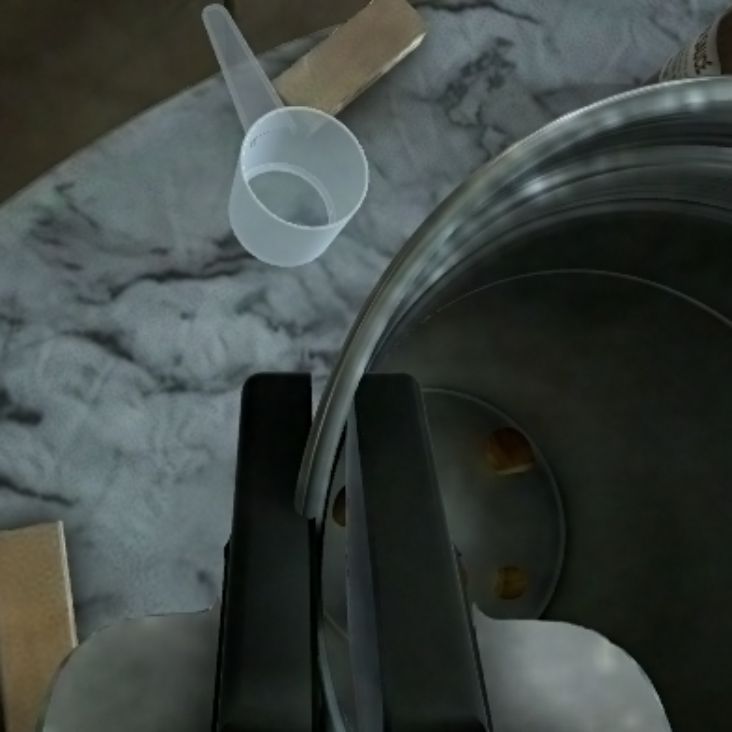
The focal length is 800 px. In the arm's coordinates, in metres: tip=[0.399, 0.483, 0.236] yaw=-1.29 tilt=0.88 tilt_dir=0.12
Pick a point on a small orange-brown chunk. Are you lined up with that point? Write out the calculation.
Small orange-brown chunk: pixel (506, 443)
Going straight down, the gripper lands at: (188, 493)
Gap right in the image ~ 0.063 m
Gap up in the image ~ 0.008 m
Image right, in the arm's axes = (cos(yaw), sin(yaw)) = (cos(-1.29), sin(-1.29)) = (0.277, -0.961)
Image up, in the arm's axes = (-sin(yaw), cos(yaw)) = (0.961, 0.277)
Move = gap right * image right + gap up * image up = 0.063 * (0.277, -0.961) + 0.008 * (0.961, 0.277) = (0.025, -0.058) m
New position = tip + move = (0.399, 0.483) + (0.025, -0.058) = (0.424, 0.425) m
Length of the move = sqrt(0.025**2 + (-0.058)**2) = 0.063 m
Lined up (within 0.02 m)? 0.063 >= 0.02, so no
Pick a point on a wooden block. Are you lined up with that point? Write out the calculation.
Wooden block: pixel (322, 81)
Going straight down, the gripper lands at: (188, 493)
Gap right in the image ~ 0.048 m
Gap up in the image ~ 0.166 m
Image right, in the arm's axes = (cos(yaw), sin(yaw)) = (cos(-1.29), sin(-1.29)) = (0.277, -0.961)
Image up, in the arm's axes = (-sin(yaw), cos(yaw)) = (0.961, 0.277)
Move = gap right * image right + gap up * image up = 0.048 * (0.277, -0.961) + 0.166 * (0.961, 0.277) = (0.173, 0.000) m
New position = tip + move = (0.399, 0.483) + (0.173, 0.000) = (0.572, 0.483) m
Length of the move = sqrt(0.173**2 + 0.000**2) = 0.173 m
Lined up (within 0.02 m)? 0.173 >= 0.02, so no
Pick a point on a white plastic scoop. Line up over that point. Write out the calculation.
White plastic scoop: pixel (303, 202)
Going straight down, the gripper lands at: (188, 493)
Gap right in the image ~ 0.044 m
Gap up in the image ~ 0.119 m
Image right, in the arm's axes = (cos(yaw), sin(yaw)) = (cos(-1.29), sin(-1.29)) = (0.277, -0.961)
Image up, in the arm's axes = (-sin(yaw), cos(yaw)) = (0.961, 0.277)
Move = gap right * image right + gap up * image up = 0.044 * (0.277, -0.961) + 0.119 * (0.961, 0.277) = (0.127, -0.009) m
New position = tip + move = (0.399, 0.483) + (0.127, -0.009) = (0.526, 0.474) m
Length of the move = sqrt(0.127**2 + (-0.009)**2) = 0.127 m
Lined up to begin with (within 0.02 m)? 0.127 >= 0.02, so no
